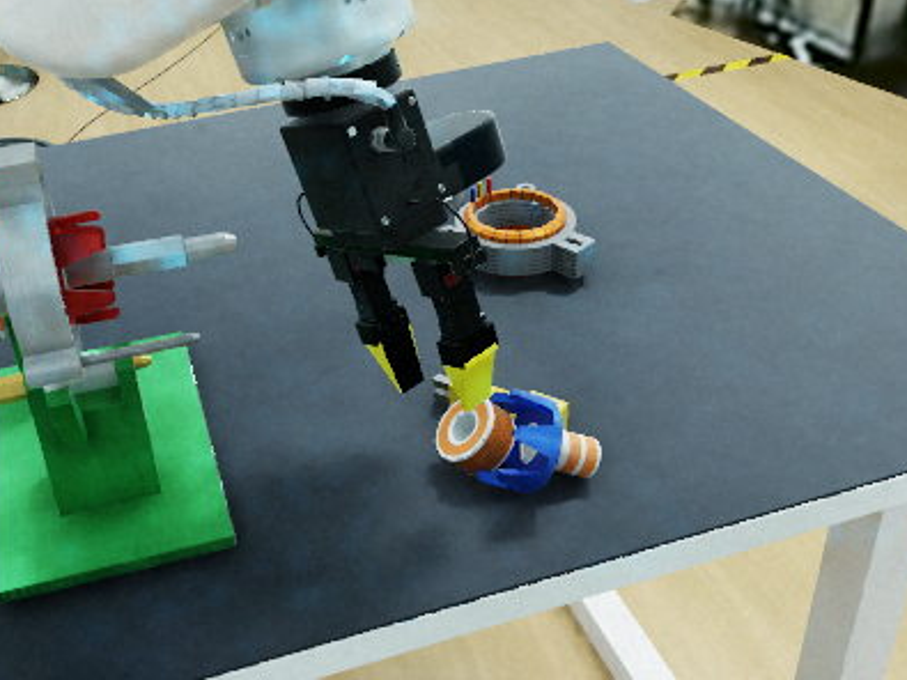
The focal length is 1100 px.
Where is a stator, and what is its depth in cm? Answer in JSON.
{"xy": [501, 221], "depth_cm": 90.1}
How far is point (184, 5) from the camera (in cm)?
41.5
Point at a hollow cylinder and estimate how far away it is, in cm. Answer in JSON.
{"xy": [478, 444], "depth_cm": 64.0}
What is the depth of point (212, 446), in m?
0.710
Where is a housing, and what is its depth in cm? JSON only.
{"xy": [49, 345], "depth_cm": 54.1}
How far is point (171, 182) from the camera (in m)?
1.040
